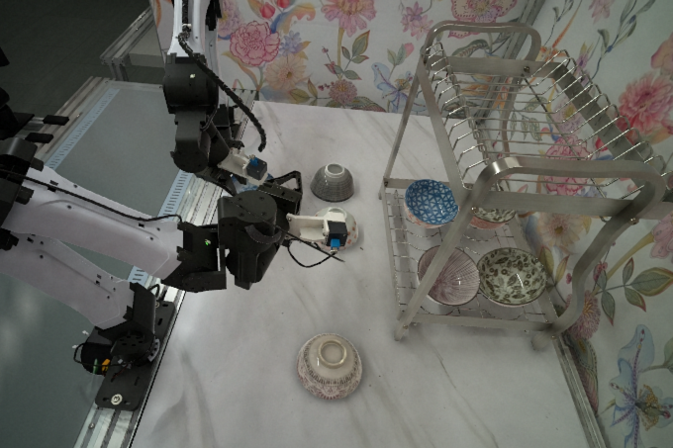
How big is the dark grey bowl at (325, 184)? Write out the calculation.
Real size ~ 10.7 cm
Edges: (310, 182), (354, 182)
Apparent size = 354 - 310 = 44 px
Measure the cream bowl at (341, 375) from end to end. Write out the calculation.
Real size ~ 11.0 cm
Edges: (305, 343), (353, 390)
Apparent size = sqrt((353 - 305)**2 + (390 - 343)**2) = 67 px
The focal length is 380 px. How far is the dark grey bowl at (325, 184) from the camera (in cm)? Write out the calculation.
Depth = focal length * real size / apparent size = 380 * 10.7 / 44 = 92.4 cm
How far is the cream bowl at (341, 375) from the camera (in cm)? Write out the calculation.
Depth = focal length * real size / apparent size = 380 * 11.0 / 67 = 62.4 cm
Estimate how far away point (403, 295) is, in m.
0.777
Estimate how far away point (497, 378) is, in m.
0.672
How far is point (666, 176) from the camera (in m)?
0.593
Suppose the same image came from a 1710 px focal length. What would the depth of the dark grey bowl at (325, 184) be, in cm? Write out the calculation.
Depth = focal length * real size / apparent size = 1710 * 10.7 / 44 = 415.8 cm
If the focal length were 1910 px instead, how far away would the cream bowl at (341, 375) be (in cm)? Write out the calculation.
Depth = focal length * real size / apparent size = 1910 * 11.0 / 67 = 313.6 cm
